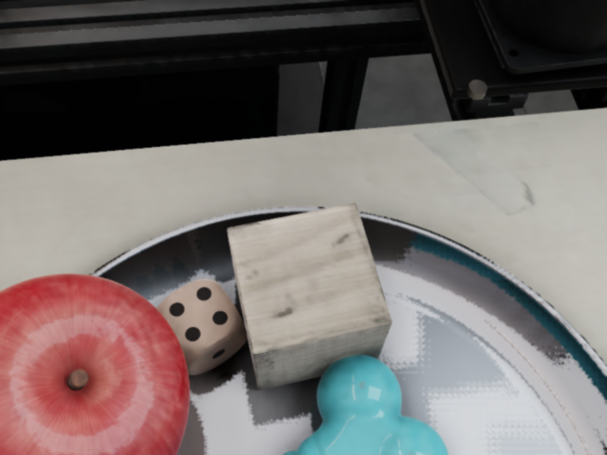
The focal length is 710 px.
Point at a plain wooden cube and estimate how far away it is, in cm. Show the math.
Position in the image: (302, 298)
Edges: (241, 309), (380, 281)
Apparent size = √((380 - 241)² + (309 - 281)²) = 142 px
Actual size ≈ 4.8 cm
Depth = focal length × actual size / apparent size = 710 × 4.8 / 142 = 24.0 cm
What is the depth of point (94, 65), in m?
0.407
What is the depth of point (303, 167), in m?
0.330
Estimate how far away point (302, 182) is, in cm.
32.6
